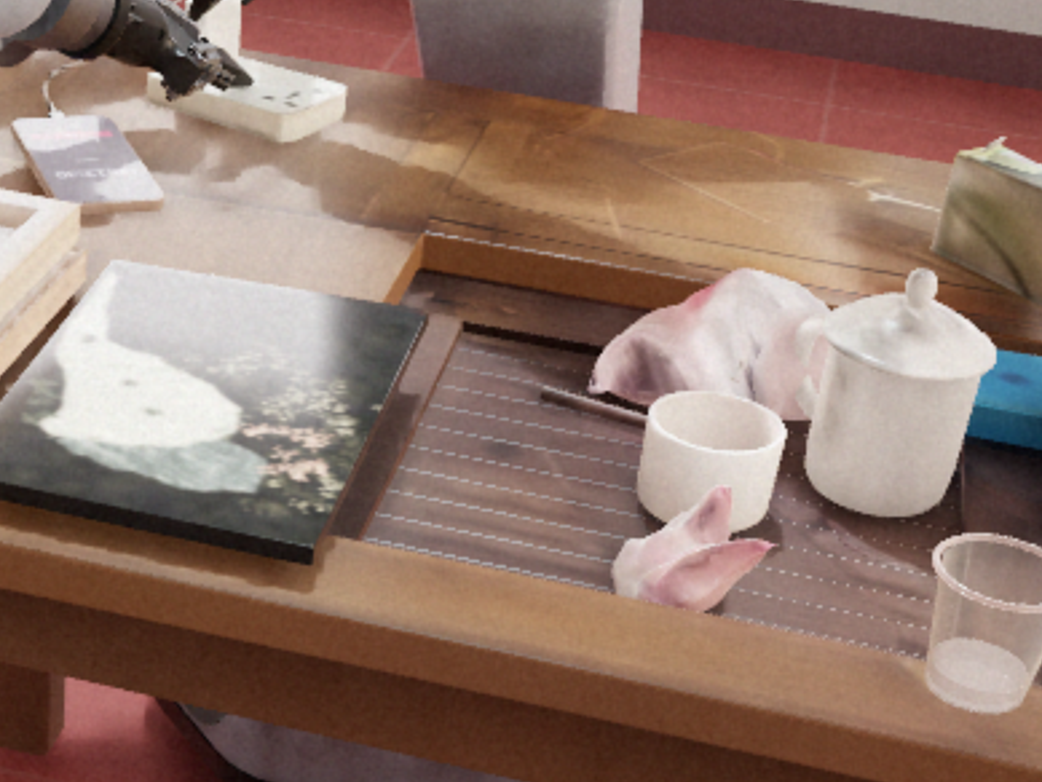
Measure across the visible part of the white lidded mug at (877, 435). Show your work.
True size ≈ 8.2 cm
Edge pixels: (812, 422), (958, 451)
Apparent size = √((958 − 812)² + (451 − 422)²) = 149 px
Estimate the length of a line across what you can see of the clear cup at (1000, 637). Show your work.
True size ≈ 8.3 cm
Edge pixels: (995, 711), (1007, 535)
Apparent size = √((1007 − 995)² + (711 − 535)²) = 176 px
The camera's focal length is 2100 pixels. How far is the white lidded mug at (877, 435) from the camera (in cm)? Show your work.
Distance = focal length × true size ÷ apparent size = 2100 × 8.2 ÷ 149 = 115.6 cm
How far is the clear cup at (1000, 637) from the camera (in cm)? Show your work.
Distance = focal length × true size ÷ apparent size = 2100 × 8.3 ÷ 176 = 99.0 cm
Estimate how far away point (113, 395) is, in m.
1.147
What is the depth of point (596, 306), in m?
1.406
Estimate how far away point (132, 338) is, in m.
1.207
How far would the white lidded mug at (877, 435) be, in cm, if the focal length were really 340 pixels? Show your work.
Distance = focal length × true size ÷ apparent size = 340 × 8.2 ÷ 149 = 18.7 cm
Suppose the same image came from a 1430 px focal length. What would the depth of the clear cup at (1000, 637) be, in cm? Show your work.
Distance = focal length × true size ÷ apparent size = 1430 × 8.3 ÷ 176 = 67.4 cm
